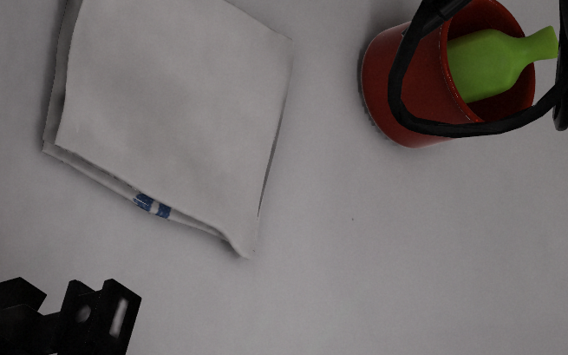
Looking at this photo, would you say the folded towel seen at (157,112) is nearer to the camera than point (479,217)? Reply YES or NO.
YES
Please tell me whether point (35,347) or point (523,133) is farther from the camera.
Point (523,133)
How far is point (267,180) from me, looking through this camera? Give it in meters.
1.32 meters
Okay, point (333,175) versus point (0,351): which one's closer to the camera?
Point (0,351)
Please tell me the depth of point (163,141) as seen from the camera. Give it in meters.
1.24 meters
